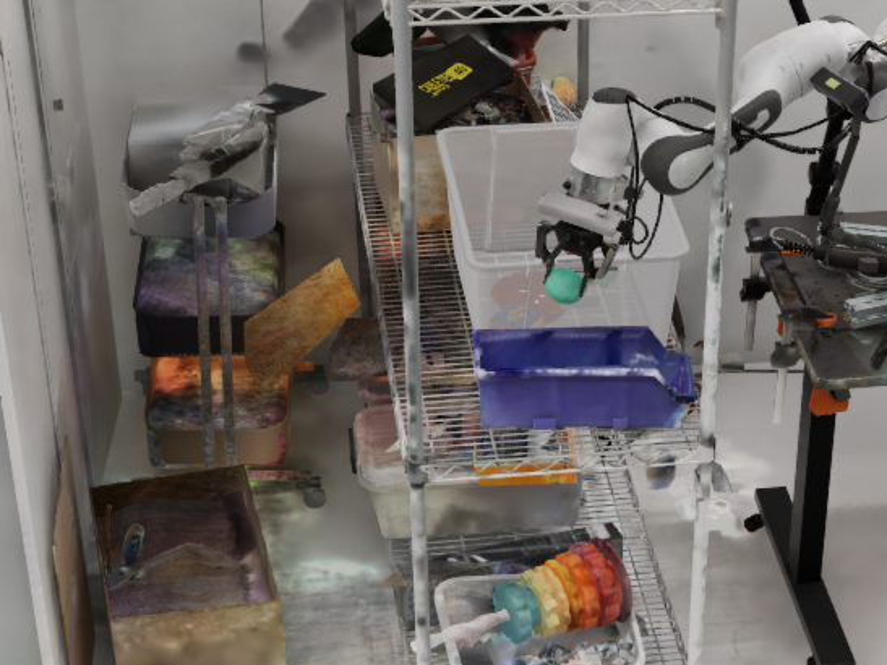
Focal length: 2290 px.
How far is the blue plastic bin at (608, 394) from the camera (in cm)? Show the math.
True size: about 17.7 cm
Opposite edges: (584, 326), (585, 426)
Apparent size = sqrt((585 - 584)^2 + (426 - 326)^2) = 100 px
Distance from the camera = focal length * true size / apparent size = 2290 * 17.7 / 100 = 405.3 cm
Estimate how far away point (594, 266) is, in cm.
382.4
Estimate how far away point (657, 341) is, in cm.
398.6
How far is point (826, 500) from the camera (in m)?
4.520
